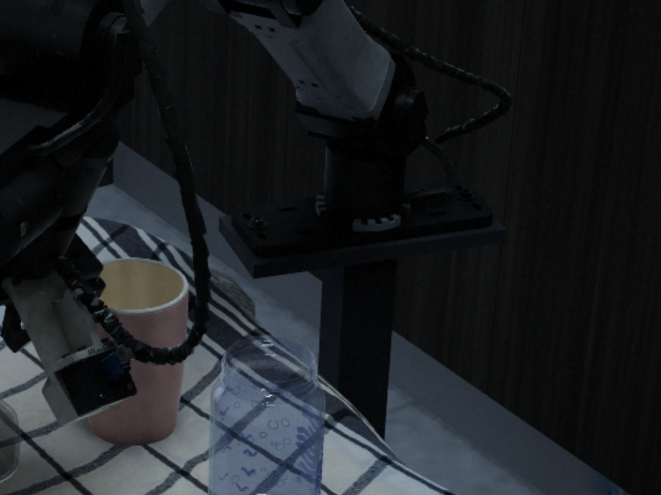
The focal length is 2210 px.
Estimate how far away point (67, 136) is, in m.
1.185
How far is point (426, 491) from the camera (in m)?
1.430
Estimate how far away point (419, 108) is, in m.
1.647
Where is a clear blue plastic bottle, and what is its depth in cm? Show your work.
Pixel: (271, 373)
Edge pixels: (209, 440), (322, 445)
Apparent span = √((322 − 209)² + (445 − 440)²) = 113 px
True span ≈ 7.0 cm
Distance from the camera = focal length × true span / apparent span = 2210 × 7.0 / 113 = 136.9 cm
